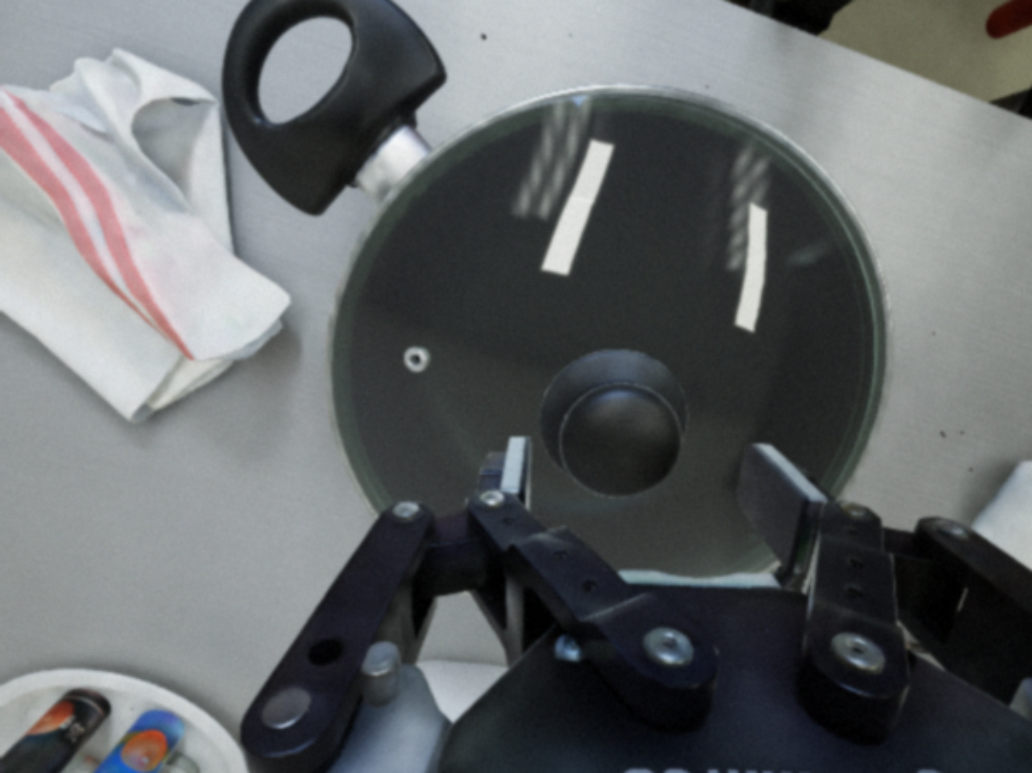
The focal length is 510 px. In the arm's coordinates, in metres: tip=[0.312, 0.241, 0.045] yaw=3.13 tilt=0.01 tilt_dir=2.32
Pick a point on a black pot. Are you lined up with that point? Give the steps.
Black pot: at (389, 67)
Where the gripper would land: (627, 447)
Offset right in the picture ≈ -0.088 m
Offset up in the picture ≈ 0.124 m
Picture right, in the arm's axes = (cos(yaw), sin(yaw)) = (cos(3.13), sin(3.13)) = (-1.000, 0.012)
Picture up, in the arm's axes = (-sin(yaw), cos(yaw)) = (-0.012, -1.000)
Move = offset right · picture right + offset up · picture up = -0.088 · (-1.000, 0.012) + 0.124 · (-0.012, -1.000) = (0.087, -0.125) m
Target = tip + move = (0.312, 0.241) + (0.087, -0.125) = (0.399, 0.116) m
Distance to move = √(0.087² + (-0.125)²) = 0.152 m
Lined up (within 0.02 m)? 0.152 ≥ 0.02, so no
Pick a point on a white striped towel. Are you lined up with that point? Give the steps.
White striped towel: at (104, 301)
Where the gripper would land: (627, 447)
Offset right in the picture ≈ -0.294 m
Offset up in the picture ≈ 0.019 m
Picture right, in the arm's axes = (cos(yaw), sin(yaw)) = (cos(3.13), sin(3.13)) = (-1.000, 0.012)
Picture up, in the arm's axes = (-sin(yaw), cos(yaw)) = (-0.012, -1.000)
Move = offset right · picture right + offset up · picture up = -0.294 · (-1.000, 0.012) + 0.019 · (-0.012, -1.000) = (0.294, -0.023) m
Target = tip + move = (0.312, 0.241) + (0.294, -0.023) = (0.606, 0.218) m
Distance to move = √(0.294² + (-0.023)²) = 0.295 m
Lined up (within 0.02 m)? 0.295 ≥ 0.02, so no
